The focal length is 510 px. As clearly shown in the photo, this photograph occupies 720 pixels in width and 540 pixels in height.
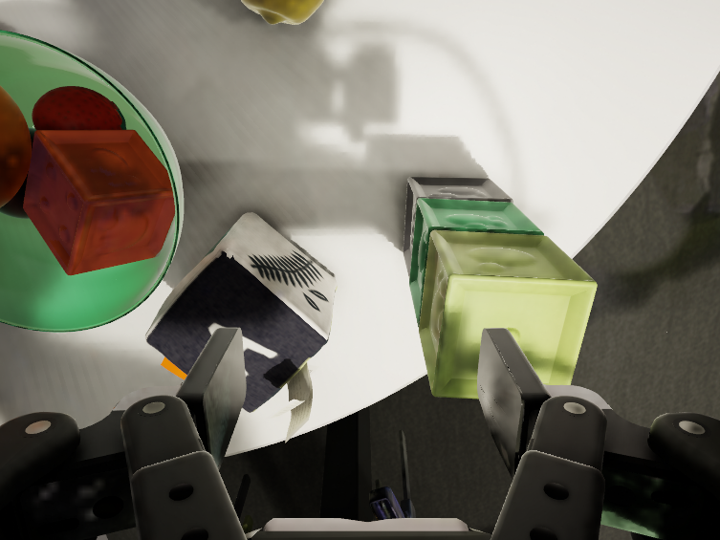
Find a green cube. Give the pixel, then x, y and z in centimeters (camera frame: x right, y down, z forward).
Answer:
(489,218), at (6.6, -2.6, 26.0)

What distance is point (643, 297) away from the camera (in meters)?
1.200

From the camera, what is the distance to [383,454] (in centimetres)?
138.7

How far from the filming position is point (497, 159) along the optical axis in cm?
32.7

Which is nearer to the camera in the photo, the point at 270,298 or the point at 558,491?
the point at 558,491

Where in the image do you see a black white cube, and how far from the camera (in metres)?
[218,291], 0.277 metres

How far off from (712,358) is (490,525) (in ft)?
2.482

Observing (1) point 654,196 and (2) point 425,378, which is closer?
(1) point 654,196

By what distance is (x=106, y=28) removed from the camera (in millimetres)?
297

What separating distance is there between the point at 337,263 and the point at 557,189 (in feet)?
0.508

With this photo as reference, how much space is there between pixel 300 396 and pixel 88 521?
196mm

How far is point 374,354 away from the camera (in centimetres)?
38.4

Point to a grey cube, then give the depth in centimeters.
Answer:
[483,191], 31.2 centimeters

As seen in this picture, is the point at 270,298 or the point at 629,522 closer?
the point at 629,522

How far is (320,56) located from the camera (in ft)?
0.995

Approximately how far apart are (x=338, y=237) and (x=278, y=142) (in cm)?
7.3

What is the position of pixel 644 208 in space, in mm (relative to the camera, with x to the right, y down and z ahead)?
(620, -133, 1113)

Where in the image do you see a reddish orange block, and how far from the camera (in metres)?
[89,181], 0.253 metres

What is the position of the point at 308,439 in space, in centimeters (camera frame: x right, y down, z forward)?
(-13.8, 45.2, 136.4)

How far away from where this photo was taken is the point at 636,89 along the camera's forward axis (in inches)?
12.24

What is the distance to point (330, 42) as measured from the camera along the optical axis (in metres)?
0.300
